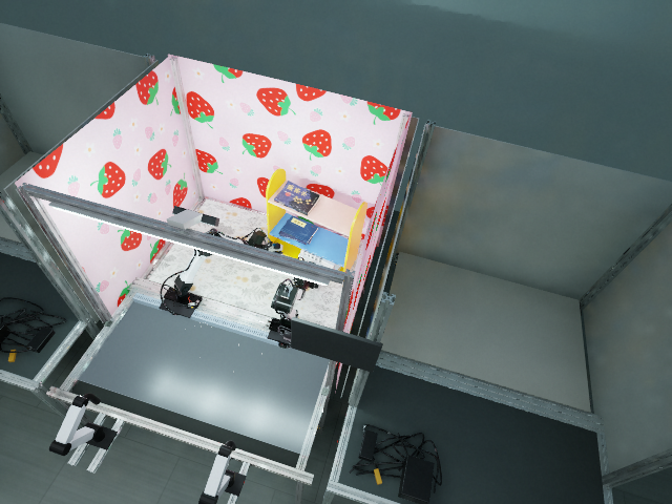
The blue book @ (306,234) sits 2.49 meters from the camera.
From the viewpoint of this photo, the dark purple book @ (295,200) is 2.30 meters away.
Seen from the camera, pixel (656,268) lies at a depth of 2.04 meters.
The range from the camera to pixel (137,189) is 2.19 meters.
Seen from the camera, pixel (380,161) lies at a depth of 2.29 meters.
The estimated depth of pixel (487,294) from the camera is 2.55 meters.
Measured in 3D, the distance from the dark purple book @ (295,200) to the blue book @ (306,234) is 0.27 meters.
Measured in 3D, the distance from pixel (464,401) to pixel (137,189) is 1.96 meters.
